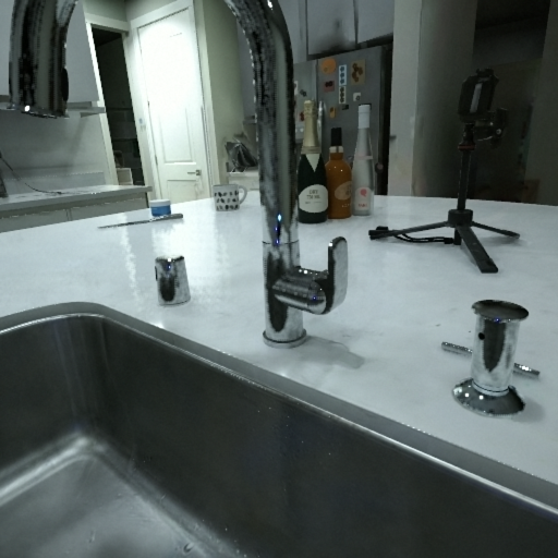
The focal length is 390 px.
Estimate how far from the lens the black tripod near column 486, row 129 is.
685 millimeters
Need depth of the white patterned mug near column 230, row 194 from the camera.
1379 millimeters
Measure the straight-line distance from the tap lever near column 330, row 280 to the spot at pixel column 316, row 338.
100 millimeters
Compute the norm of the vector from the spot at pixel column 419, row 348 to the frosted bottle near column 364, row 183.
804 millimeters
Tell me the distance from the viewpoint to the soap dispenser plunger near column 499, row 334.
288 millimeters
What distance is the spot at pixel column 354, row 238 from the camera at?
895 millimeters
distance camera the frosted bottle near column 364, row 183
1120 millimeters
Estimate depth: the tap lever near column 330, row 280.
359 millimeters
